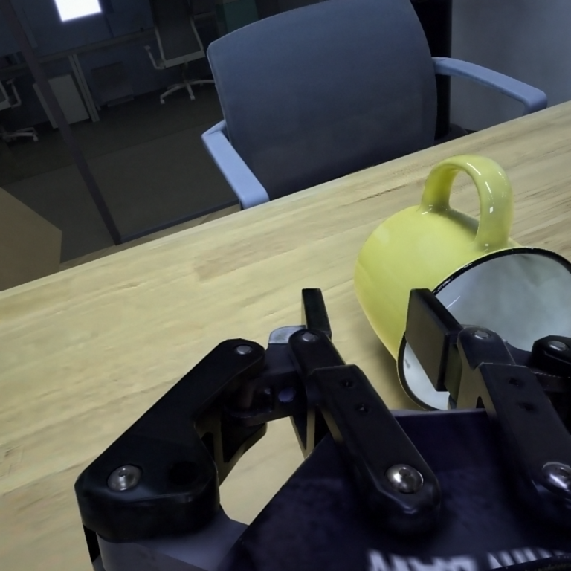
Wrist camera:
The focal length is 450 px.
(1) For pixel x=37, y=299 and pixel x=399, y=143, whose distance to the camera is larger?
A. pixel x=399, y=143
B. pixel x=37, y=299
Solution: A. pixel x=399, y=143
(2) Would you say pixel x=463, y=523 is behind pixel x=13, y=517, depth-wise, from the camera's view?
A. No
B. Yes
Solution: A. No
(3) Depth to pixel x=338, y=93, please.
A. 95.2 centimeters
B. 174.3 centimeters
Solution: A. 95.2 centimeters
